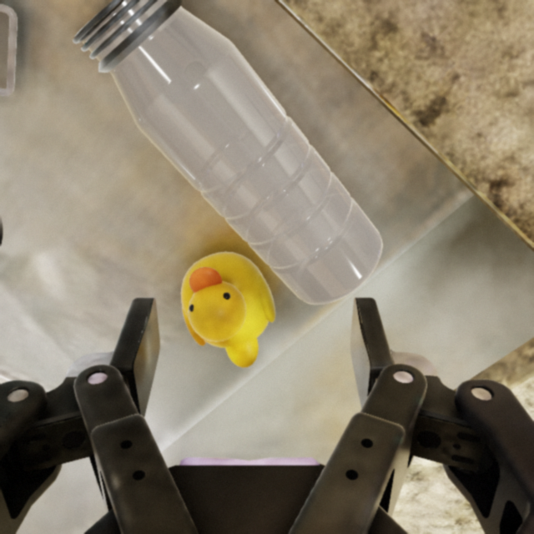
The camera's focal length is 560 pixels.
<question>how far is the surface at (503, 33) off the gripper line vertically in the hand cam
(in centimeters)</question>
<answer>Up: 8.7 cm</answer>
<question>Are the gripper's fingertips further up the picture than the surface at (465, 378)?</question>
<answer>Yes</answer>
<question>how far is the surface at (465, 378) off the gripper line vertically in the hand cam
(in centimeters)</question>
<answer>Down: 8.1 cm</answer>
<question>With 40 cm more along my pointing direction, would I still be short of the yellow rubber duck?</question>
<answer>No</answer>
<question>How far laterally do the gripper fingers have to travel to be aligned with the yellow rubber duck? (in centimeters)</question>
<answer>Left: 1.0 cm</answer>
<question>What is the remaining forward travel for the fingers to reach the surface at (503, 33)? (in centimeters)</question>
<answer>About 2.2 cm</answer>
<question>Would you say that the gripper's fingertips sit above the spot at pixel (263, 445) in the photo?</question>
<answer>Yes</answer>
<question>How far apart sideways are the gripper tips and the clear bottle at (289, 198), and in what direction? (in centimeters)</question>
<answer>Right: 1.6 cm</answer>
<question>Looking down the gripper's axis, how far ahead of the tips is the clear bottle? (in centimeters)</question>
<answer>About 12.5 cm</answer>
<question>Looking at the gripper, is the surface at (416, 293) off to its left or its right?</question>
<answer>Right</answer>
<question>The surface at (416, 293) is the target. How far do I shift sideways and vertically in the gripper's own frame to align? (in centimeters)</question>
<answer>Right: 10.0 cm, down: 8.0 cm</answer>
